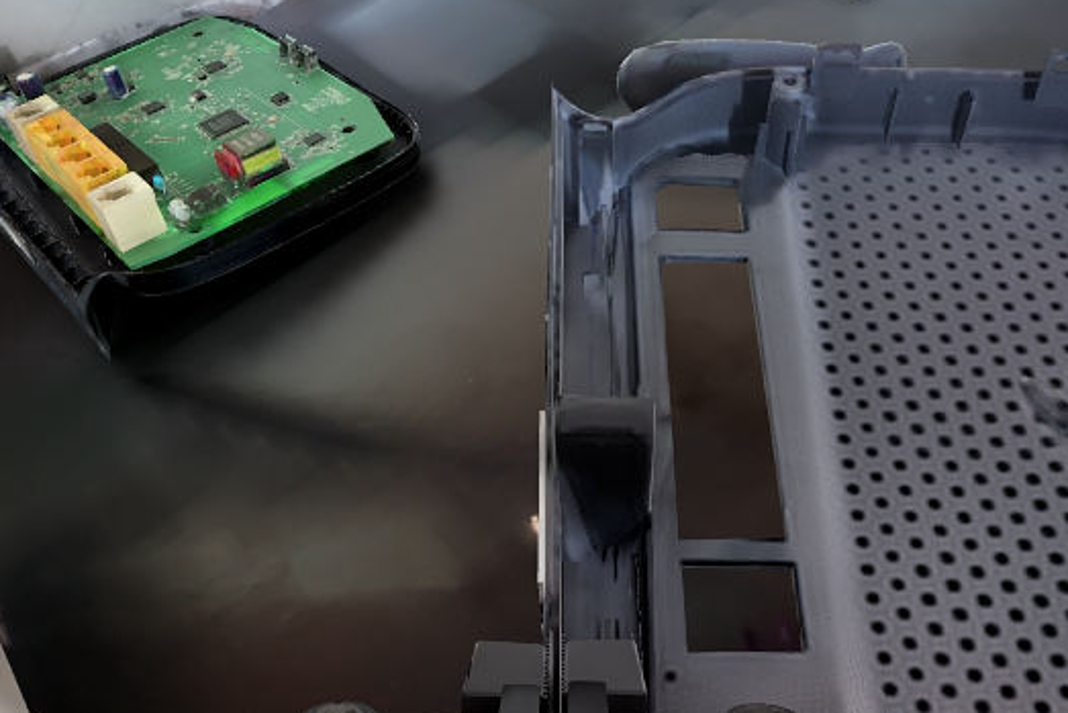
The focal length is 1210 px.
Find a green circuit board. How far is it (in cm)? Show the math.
Location: (178, 146)
Endpoints: (42, 179), (305, 45)
Apparent span = √((305 − 42)² + (179 − 45)²) = 295 px
Physical span ≈ 10.5 cm
Depth = focal length × physical span / apparent span = 1210 × 10.5 / 295 = 43.1 cm
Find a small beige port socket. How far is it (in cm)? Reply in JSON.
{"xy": [15, 115], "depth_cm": 41.9}
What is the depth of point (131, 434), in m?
0.35
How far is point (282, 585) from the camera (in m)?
0.30
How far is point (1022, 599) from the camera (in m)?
0.17
